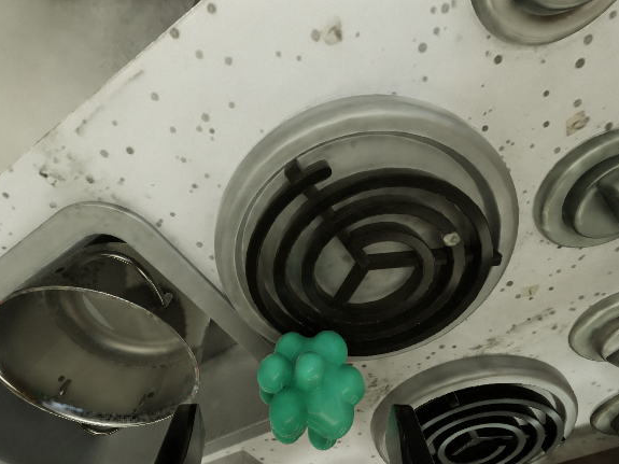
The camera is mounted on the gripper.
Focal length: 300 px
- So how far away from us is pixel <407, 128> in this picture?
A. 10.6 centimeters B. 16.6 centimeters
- A
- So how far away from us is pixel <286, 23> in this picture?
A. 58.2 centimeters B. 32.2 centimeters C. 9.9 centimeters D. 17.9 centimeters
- C
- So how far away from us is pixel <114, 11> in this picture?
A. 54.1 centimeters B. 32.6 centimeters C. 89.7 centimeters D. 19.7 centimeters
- A
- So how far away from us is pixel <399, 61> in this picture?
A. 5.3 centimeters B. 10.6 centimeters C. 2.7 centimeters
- B
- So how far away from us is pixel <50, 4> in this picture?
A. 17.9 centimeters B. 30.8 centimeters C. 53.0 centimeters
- C
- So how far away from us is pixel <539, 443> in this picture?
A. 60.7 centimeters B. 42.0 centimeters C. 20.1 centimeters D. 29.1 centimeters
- C
